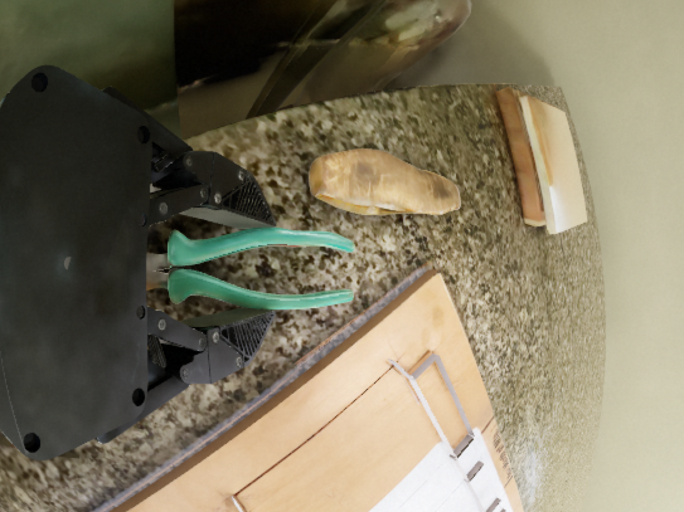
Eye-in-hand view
the brown lumpy block seen at [406, 184] further than 10 cm from cam
True or false?
=> true
How far does the camera sit from the green handled pliers seen at [178, 253] (centimetres)? Roughly is fine.
=> 16
Roughly how much farther back than the point at [315, 185] is the point at [440, 181] (centimetres)? Roughly is fine.
=> 5
How far back from the lens is the point at [534, 42] (centimetres)? Roughly is fine.
=> 61
